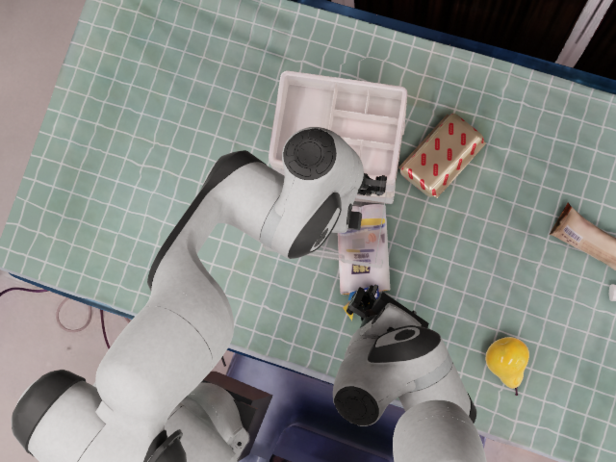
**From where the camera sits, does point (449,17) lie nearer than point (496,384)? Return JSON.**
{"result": false}

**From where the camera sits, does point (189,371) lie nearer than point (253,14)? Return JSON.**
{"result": true}

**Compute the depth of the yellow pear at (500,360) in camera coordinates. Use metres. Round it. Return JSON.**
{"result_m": 1.7}

